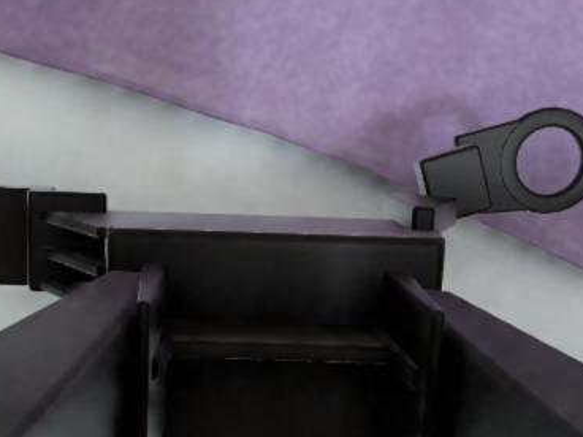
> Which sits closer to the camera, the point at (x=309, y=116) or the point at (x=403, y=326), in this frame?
the point at (x=403, y=326)
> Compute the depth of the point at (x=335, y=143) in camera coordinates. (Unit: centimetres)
17.9 cm
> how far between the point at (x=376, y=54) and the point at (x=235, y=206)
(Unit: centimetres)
4.1 cm
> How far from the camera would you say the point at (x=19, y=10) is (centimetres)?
18.1 cm
